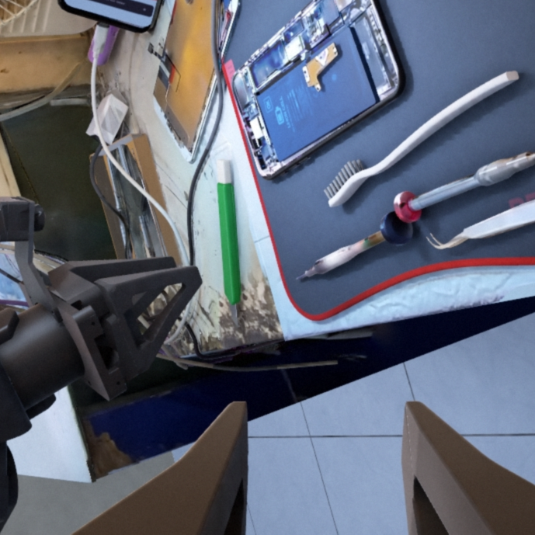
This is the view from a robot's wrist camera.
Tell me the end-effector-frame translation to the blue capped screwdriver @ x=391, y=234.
right 0.048 m, down 0.094 m, forward 0.288 m

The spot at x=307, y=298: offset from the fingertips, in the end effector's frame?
right 0.004 m, down 0.179 m, forward 0.367 m

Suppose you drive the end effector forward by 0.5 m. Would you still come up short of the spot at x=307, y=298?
no

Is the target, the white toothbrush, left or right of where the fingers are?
right

